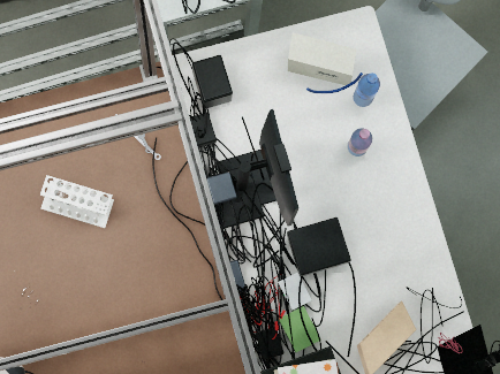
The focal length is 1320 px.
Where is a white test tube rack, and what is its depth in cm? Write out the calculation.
Pixel: (90, 208)
Edges: (41, 191), (110, 212)
Size in pixels = sqrt((110 - 41)^2 + (212 - 191)^2) = 72 px
Actual size ≈ 23.9 cm
Distance = focal length * actual size / size in pixels = 1320 * 23.9 / 72 = 438.2 cm
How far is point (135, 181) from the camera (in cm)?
432.6
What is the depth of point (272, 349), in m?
4.187
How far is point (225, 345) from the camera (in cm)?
422.0
